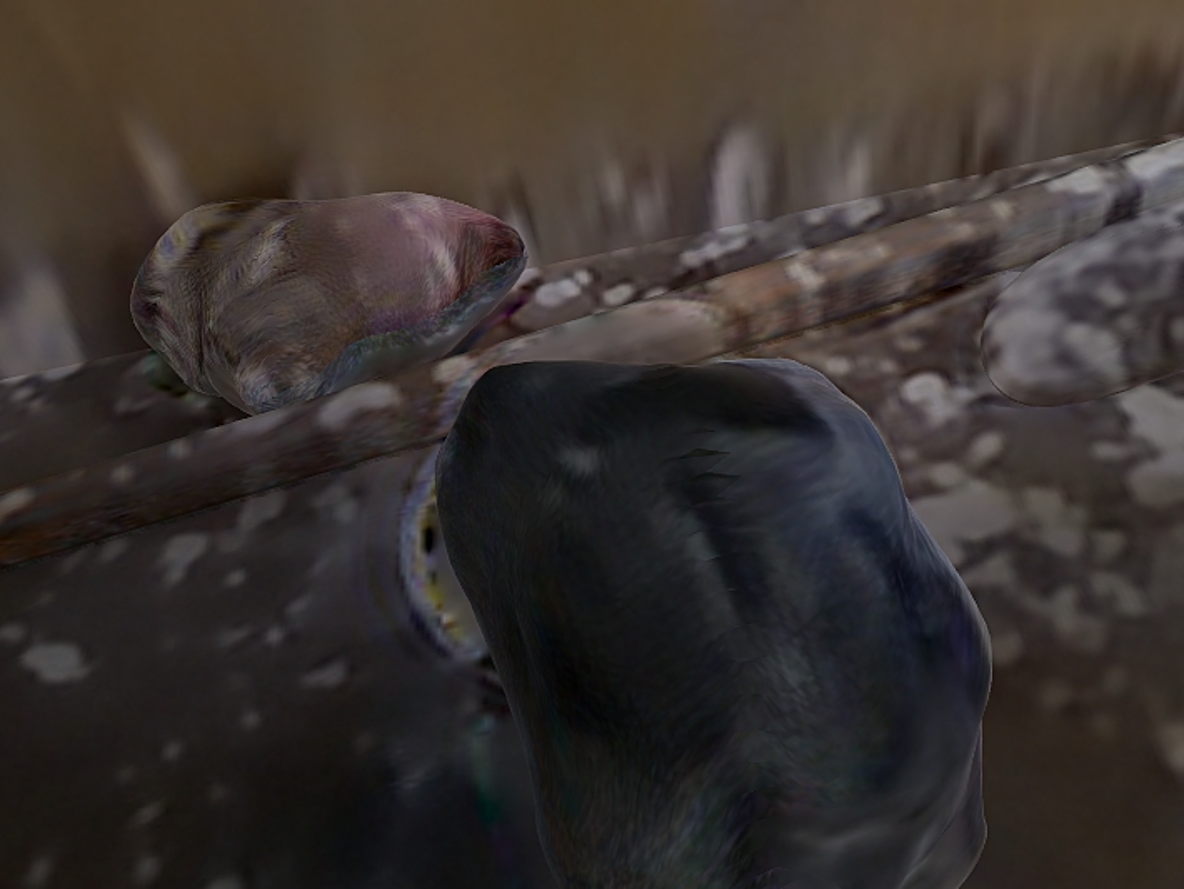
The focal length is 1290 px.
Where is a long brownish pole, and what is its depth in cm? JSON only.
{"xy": [245, 449], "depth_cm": 61.8}
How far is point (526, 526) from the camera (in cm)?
30.3
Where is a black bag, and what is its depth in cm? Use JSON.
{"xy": [741, 701], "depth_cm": 27.5}
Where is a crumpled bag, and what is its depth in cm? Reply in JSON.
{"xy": [290, 314], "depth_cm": 61.1}
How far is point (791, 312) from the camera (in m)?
0.617
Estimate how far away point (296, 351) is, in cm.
61.9
